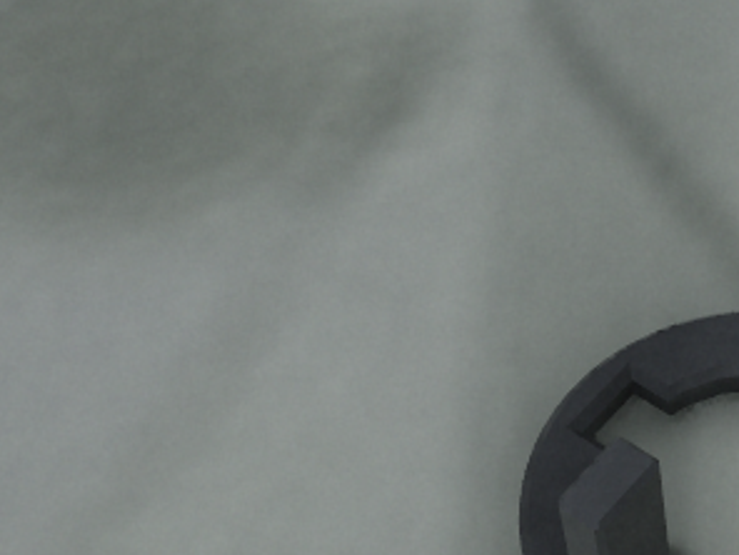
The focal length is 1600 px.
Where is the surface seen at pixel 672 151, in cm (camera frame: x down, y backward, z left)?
(-1.6, -20.3, -3.9)

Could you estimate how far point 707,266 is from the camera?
0.622ft

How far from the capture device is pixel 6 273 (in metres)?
0.212

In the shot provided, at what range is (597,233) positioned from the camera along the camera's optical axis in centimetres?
19.6

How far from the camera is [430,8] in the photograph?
230 millimetres

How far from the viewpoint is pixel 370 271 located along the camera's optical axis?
20.0cm

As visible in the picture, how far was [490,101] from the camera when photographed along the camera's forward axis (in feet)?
0.707

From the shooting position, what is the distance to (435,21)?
22.8cm

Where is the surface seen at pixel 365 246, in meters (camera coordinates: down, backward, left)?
(-0.004, -0.203, 0.000)

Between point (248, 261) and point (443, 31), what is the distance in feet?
0.153

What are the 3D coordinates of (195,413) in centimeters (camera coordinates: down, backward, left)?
(1.6, -19.1, 2.0)

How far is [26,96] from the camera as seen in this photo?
23.5 cm

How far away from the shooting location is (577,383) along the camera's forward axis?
6.96 inches
